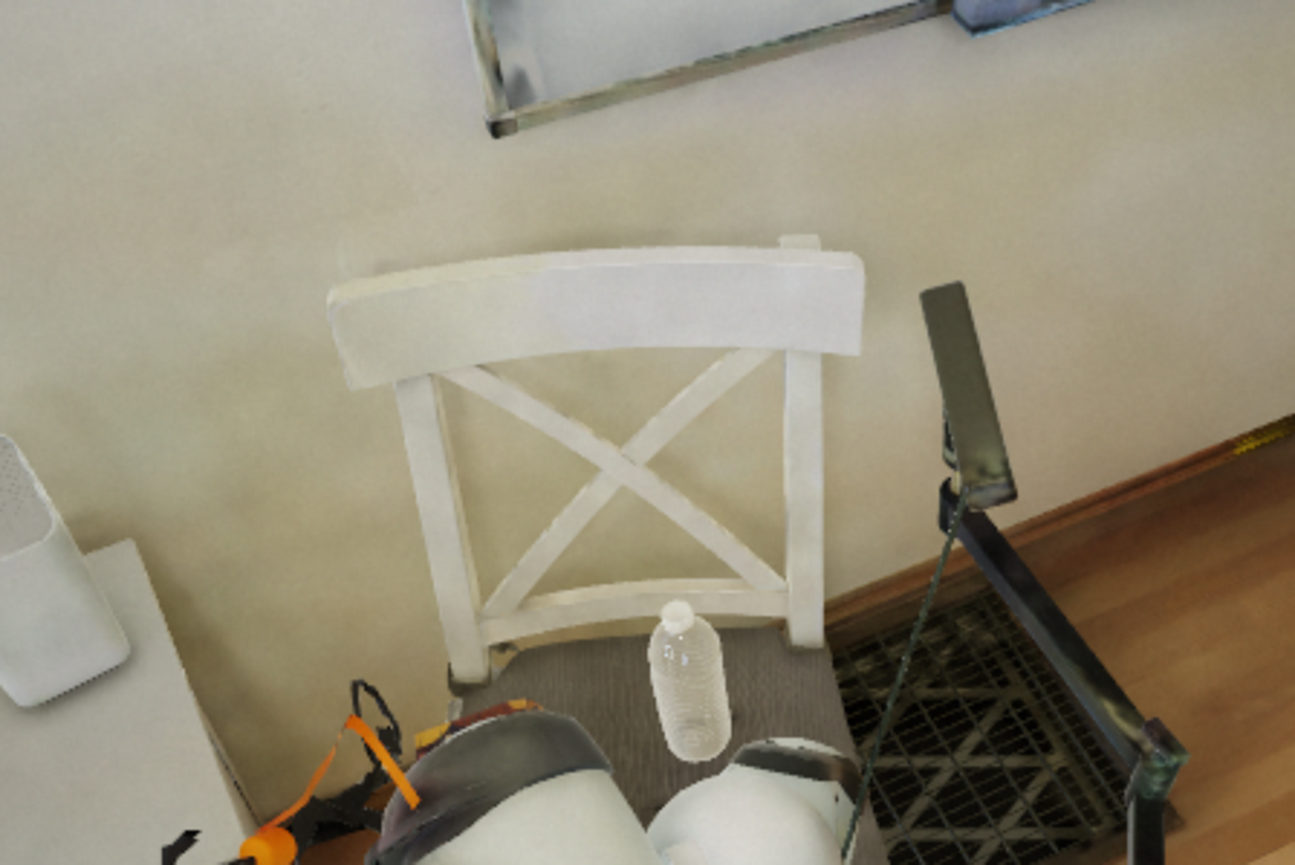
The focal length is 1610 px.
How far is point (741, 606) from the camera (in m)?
1.577
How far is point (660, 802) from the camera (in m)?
1.493
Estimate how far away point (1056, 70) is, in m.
1.666
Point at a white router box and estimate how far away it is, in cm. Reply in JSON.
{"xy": [47, 591], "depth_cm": 127.1}
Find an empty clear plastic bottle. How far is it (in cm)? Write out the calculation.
Position in the image: (709, 727)
Opposite edges: (656, 695), (725, 685)
Size in pixels = √((725 − 656)² + (695 − 685)²) = 70 px
Actual size ≈ 6.1 cm
Depth = focal length × actual size ÷ size in pixels = 1610 × 6.1 ÷ 70 = 140.3 cm
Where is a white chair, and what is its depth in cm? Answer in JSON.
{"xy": [819, 302], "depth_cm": 133.9}
